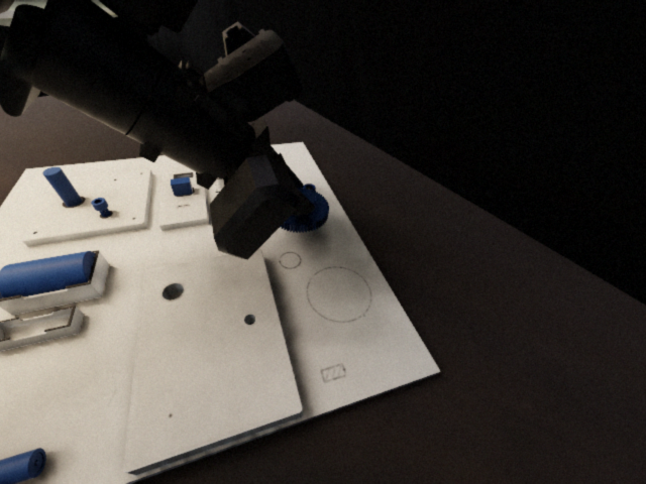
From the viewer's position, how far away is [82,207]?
301 mm

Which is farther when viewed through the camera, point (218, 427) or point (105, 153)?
point (105, 153)

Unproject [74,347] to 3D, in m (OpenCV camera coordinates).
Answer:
(-0.193, 0.081, 0.207)

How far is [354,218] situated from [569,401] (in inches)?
9.81

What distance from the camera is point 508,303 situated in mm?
282

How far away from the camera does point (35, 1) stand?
1.14 metres

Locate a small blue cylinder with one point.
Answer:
(57,177)

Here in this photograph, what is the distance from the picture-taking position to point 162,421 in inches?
6.68

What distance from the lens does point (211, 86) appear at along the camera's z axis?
177 mm

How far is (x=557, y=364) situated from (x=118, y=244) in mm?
422

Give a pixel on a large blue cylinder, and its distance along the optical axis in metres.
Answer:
(72, 269), 0.220 metres

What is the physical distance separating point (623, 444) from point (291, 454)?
0.766ft

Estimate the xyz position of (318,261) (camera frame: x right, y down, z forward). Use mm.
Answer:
(-6, 20, 288)

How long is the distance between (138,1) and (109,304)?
8.72 inches

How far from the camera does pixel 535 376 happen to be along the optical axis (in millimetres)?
234

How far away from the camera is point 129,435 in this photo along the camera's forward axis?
0.16m

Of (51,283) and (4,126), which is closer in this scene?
(51,283)

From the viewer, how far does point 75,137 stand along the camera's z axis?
429 millimetres
